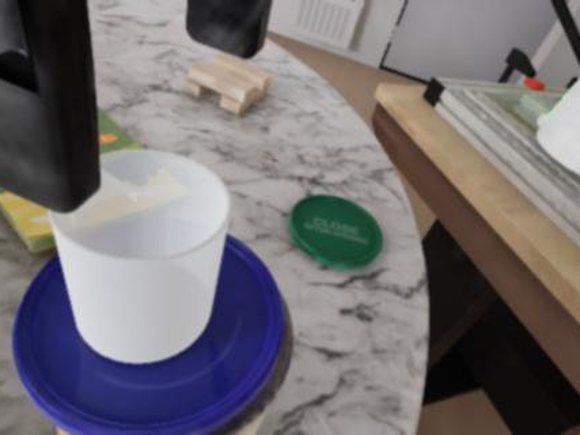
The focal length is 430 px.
The depth of the green lid at pixel (322, 216) is 0.39 m.
The depth of the wooden block at pixel (203, 76) is 0.49 m.
The depth of the point at (342, 411) is 0.27 m.
The depth of the point at (201, 360) is 0.13 m.
The depth of the point at (304, 116) is 0.54 m.
The depth of the point at (462, 193) is 0.60 m.
Comparing the point at (34, 343) and the point at (347, 178), the more distant object is the point at (347, 178).
As far as I can tell, the point at (30, 358) is 0.12 m from the camera.
